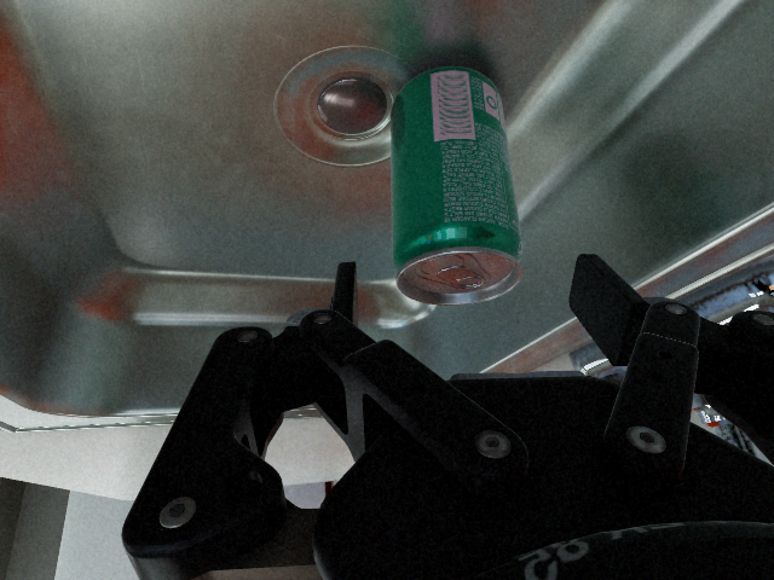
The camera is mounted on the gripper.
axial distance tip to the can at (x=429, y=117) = 2.3 inches
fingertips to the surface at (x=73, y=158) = 8.5 inches
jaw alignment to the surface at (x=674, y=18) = right: 3.5 inches / up: 3.3 inches
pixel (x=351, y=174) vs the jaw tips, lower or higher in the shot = higher
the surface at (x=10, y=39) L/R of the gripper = left
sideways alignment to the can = left: 0.3 inches
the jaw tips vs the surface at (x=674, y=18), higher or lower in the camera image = lower
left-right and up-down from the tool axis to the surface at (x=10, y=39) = left: 6.9 inches / up: 3.0 inches
